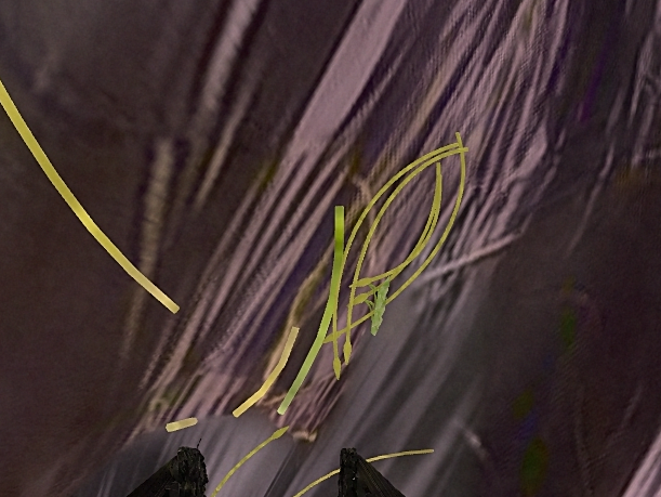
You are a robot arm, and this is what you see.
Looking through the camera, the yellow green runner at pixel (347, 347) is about 0.36 m away.
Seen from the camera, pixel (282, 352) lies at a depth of 0.37 m.
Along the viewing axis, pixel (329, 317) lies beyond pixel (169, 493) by 0.31 m.
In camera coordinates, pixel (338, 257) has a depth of 0.36 m.
